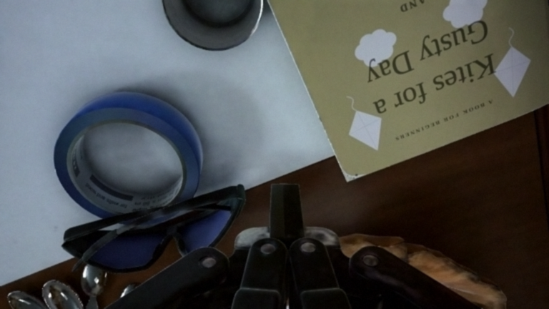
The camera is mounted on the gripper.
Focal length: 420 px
Input: Looking at the image, how far left or right of the fingertips is the sunglasses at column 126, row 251 (inches)? Answer in a sentence.
Output: That's 4.6 inches left.
Input: Tell the distance of the fingers tips to the blue tape roll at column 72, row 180. (in inches) Tell me briefly.
Output: 6.9 inches away.
Input: What distance along the pointing axis separates the jaws from the point at column 233, row 234 (inches)? Tell me briefly.
Output: 5.1 inches ahead.
Input: What is the full left/right, up/down, forward/back move of the jaws toward the point at column 266, row 207 (inches)? Tell me briefly.
Output: Approximately 0.4 inches left, 3.6 inches down and 5.0 inches forward.
Input: Exercise: find the lateral displacement from the fingertips to the point at column 233, row 234. (in inches) Tell me briefly.
Output: 1.5 inches left, roughly.
